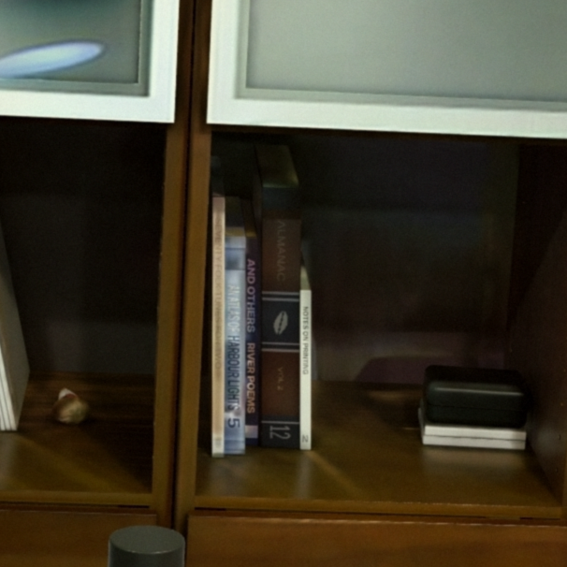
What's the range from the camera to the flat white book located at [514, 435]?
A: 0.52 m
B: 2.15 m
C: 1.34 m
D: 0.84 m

B

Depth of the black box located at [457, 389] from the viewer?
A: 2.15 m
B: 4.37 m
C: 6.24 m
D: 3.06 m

A

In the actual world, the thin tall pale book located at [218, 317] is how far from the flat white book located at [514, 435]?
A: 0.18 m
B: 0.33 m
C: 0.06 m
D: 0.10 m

B

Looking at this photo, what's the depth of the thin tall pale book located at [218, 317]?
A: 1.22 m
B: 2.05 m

B

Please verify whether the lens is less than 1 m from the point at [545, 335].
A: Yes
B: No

B

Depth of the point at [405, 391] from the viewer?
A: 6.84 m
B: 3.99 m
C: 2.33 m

C

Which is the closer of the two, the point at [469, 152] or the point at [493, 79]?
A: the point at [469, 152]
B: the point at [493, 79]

B

